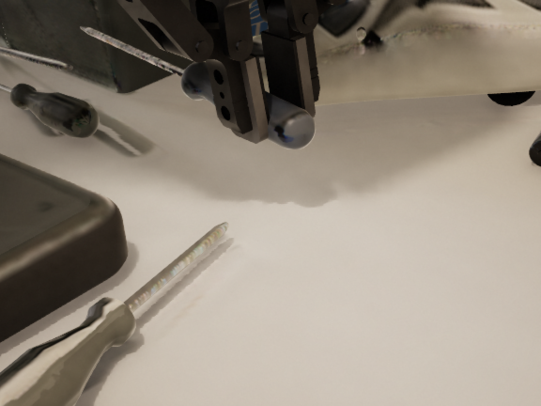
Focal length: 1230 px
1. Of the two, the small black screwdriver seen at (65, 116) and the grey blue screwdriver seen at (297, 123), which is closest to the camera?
grey blue screwdriver
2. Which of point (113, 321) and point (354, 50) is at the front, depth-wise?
point (113, 321)
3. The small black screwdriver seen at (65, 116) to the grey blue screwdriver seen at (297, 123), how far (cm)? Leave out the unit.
15.7
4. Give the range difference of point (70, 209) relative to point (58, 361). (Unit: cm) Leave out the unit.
7.3
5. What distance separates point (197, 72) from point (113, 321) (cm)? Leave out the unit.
14.8
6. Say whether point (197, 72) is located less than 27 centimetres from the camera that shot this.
No.
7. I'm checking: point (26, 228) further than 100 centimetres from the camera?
No.
